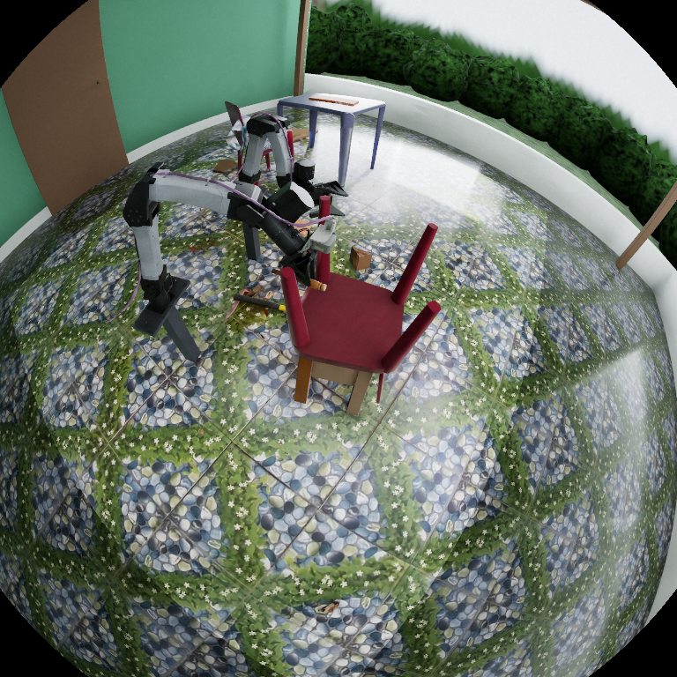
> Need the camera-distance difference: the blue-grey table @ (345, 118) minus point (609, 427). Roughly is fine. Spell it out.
thirty-seven centimetres
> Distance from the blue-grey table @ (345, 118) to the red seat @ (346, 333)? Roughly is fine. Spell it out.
one hundred fifty-seven centimetres
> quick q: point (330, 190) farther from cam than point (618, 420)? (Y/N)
N
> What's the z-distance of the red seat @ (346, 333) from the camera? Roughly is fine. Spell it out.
seventy-six centimetres
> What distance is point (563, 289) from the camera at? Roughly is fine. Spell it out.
one hundred sixty-seven centimetres
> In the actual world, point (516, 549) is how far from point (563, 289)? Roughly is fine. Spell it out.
one hundred seventy-seven centimetres
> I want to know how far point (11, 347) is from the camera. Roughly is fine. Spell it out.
ninety-four centimetres
